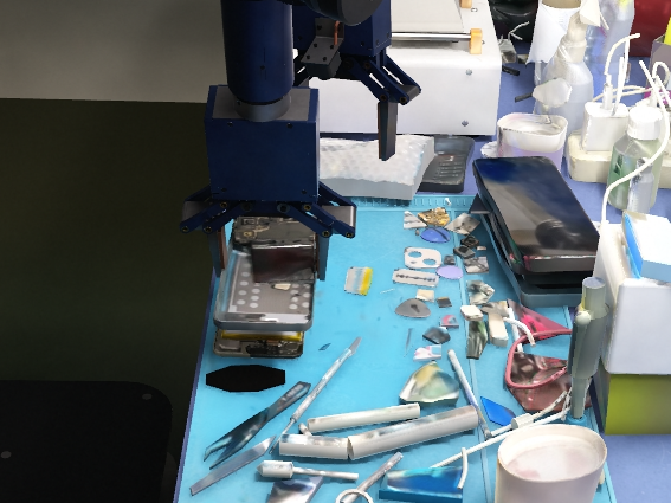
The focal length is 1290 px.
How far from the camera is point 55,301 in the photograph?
2.481 m

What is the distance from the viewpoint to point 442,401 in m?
1.009

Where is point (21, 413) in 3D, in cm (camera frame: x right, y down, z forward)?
(-38.6, 20.0, 159.0)

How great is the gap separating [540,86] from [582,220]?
0.734 ft

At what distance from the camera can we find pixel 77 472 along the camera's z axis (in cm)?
149.7

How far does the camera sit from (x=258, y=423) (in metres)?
0.988

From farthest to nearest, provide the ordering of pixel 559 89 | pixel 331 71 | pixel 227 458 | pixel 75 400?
pixel 75 400 → pixel 559 89 → pixel 331 71 → pixel 227 458

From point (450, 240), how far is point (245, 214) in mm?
277

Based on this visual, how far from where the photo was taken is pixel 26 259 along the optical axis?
8.556 feet

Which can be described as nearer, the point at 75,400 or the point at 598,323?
the point at 598,323

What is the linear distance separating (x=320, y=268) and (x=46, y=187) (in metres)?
1.918

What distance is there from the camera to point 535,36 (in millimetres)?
1497

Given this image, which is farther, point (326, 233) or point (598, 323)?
point (326, 233)

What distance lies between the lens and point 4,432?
1558 mm

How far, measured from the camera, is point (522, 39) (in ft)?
5.350

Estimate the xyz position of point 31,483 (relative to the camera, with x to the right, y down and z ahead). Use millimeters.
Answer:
(-349, 266, 1481)

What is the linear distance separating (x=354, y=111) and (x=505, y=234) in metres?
0.310
